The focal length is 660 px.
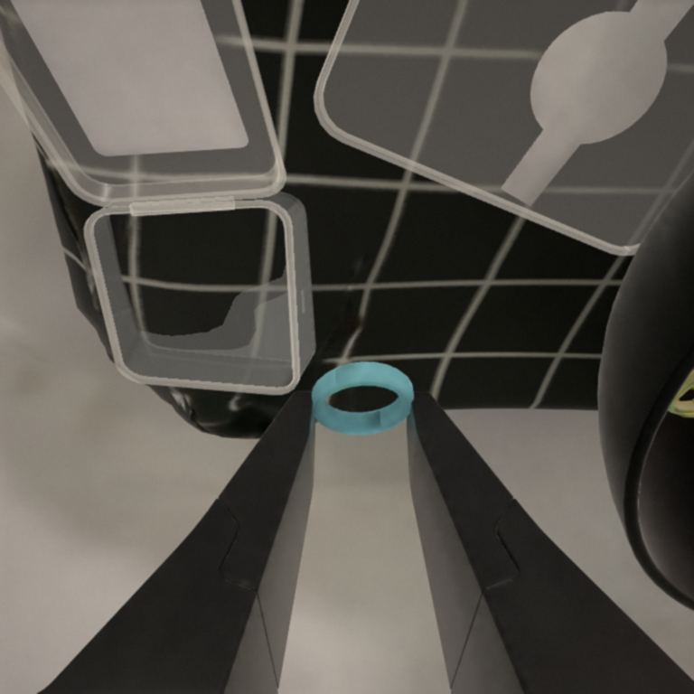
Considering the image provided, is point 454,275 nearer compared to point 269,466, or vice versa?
point 269,466

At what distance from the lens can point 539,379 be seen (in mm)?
232

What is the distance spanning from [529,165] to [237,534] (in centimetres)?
12.2

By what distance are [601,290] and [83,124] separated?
0.499ft

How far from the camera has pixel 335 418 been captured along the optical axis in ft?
0.44

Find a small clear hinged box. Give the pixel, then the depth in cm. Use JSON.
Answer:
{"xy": [107, 85], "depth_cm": 13.9}

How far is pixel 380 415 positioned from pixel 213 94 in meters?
0.08

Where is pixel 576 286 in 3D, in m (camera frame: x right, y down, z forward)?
(0.070, -0.019, 0.202)

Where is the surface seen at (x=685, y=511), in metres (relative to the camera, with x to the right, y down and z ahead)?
(0.101, 0.049, 0.196)

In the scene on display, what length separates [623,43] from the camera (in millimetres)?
148

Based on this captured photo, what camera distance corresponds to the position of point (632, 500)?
14.1 centimetres

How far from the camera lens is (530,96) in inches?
6.15

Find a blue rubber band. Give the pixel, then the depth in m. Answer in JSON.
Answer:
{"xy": [390, 376], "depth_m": 0.124}

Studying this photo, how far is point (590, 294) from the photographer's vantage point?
205mm

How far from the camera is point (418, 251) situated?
0.628 ft

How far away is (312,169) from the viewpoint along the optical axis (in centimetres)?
17.1

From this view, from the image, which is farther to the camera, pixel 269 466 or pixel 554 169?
pixel 554 169

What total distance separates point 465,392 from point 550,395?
1.24 inches

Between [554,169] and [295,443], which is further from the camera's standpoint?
[554,169]
